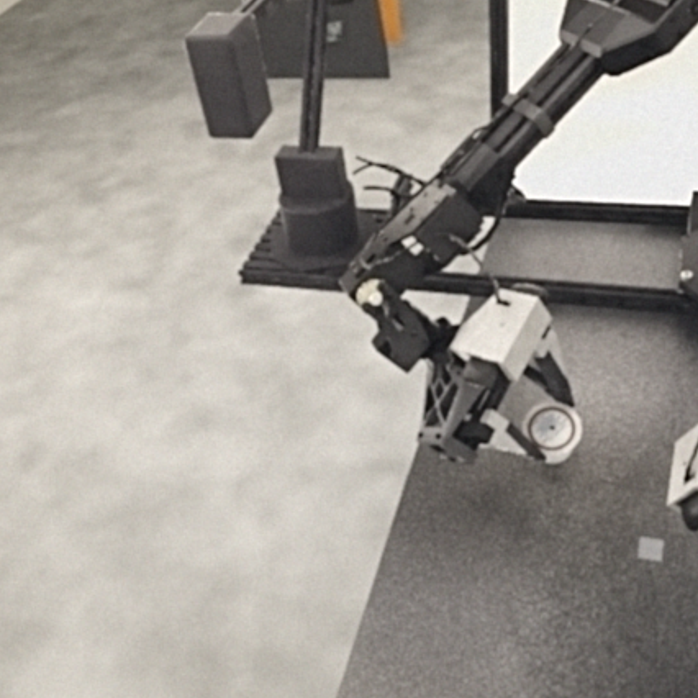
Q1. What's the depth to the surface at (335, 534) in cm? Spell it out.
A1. One hundred sixty-nine centimetres

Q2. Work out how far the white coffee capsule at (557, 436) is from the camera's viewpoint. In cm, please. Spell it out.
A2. Seventy-six centimetres

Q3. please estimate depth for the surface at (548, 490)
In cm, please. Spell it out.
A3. Seventy-eight centimetres

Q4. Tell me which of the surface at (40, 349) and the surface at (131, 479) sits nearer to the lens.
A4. The surface at (131, 479)

